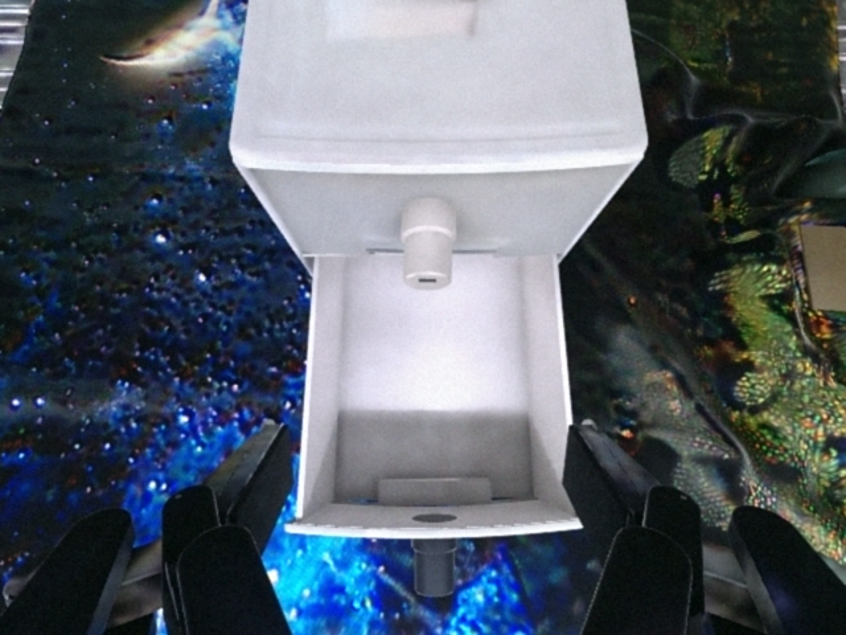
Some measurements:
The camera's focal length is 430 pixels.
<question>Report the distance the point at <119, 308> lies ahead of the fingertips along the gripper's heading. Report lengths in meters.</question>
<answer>approx. 0.224 m</answer>
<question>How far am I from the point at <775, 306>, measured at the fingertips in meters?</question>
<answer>approx. 0.335 m</answer>
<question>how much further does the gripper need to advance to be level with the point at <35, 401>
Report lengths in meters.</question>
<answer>approx. 0.182 m</answer>
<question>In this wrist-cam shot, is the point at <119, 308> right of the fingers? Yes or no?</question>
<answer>no</answer>
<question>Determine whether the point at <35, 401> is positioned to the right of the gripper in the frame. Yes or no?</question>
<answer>no</answer>
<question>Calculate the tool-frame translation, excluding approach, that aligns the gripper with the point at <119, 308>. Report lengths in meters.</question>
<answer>left by 0.253 m, down by 0.022 m</answer>
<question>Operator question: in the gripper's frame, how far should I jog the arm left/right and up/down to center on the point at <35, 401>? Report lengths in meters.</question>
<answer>left by 0.303 m, down by 0.086 m</answer>
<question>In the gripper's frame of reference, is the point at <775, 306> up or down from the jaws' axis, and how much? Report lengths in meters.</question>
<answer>down by 0.014 m</answer>
